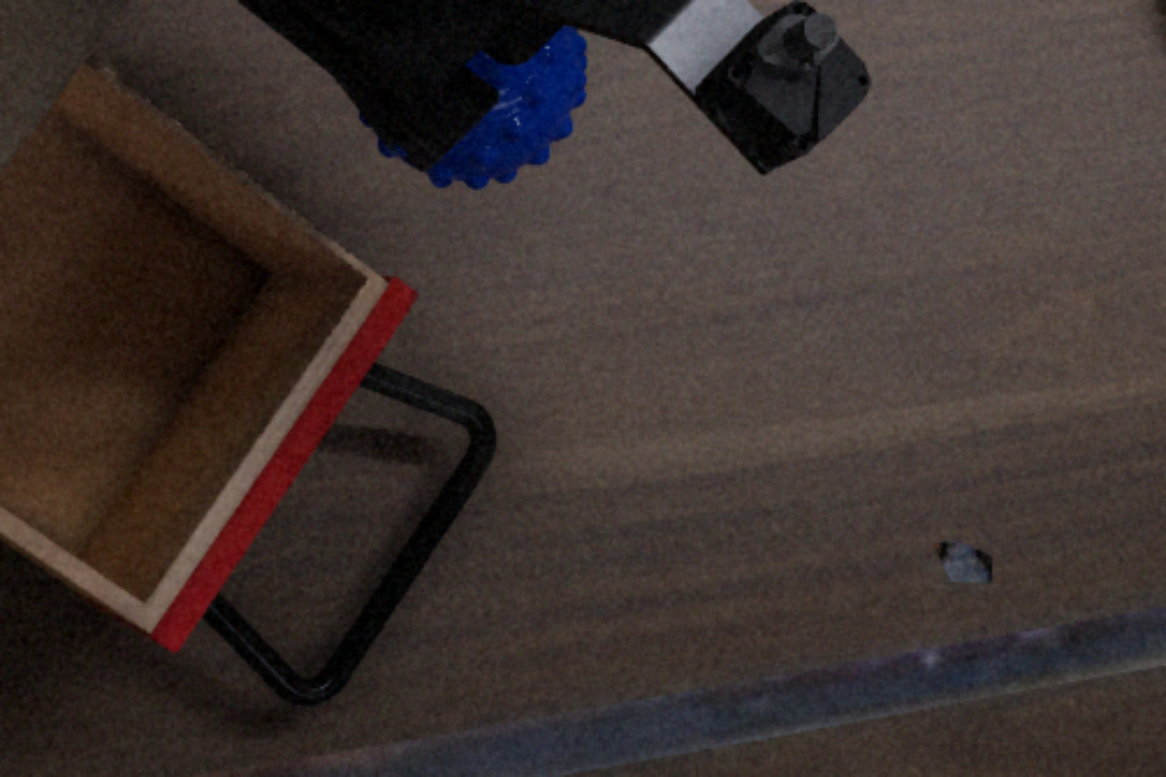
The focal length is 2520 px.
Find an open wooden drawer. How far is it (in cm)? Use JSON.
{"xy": [147, 439], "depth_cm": 73.8}
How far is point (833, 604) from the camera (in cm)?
78.1
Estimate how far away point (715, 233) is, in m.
0.790
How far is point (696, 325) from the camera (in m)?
0.785
